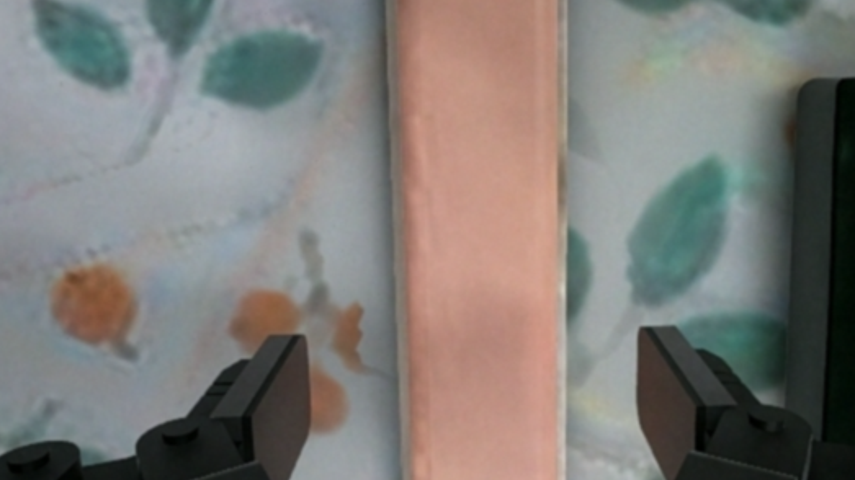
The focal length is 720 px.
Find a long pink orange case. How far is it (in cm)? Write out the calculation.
Pixel: (505, 438)
Edges: (403, 222), (557, 222)
Size in the image = 557 - 403 = 154 px
Real size: about 4.2 cm
Depth = focal length * real size / size in the image = 720 * 4.2 / 154 = 19.6 cm
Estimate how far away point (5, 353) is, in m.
0.223
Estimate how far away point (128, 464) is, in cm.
10.6
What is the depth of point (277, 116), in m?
0.212
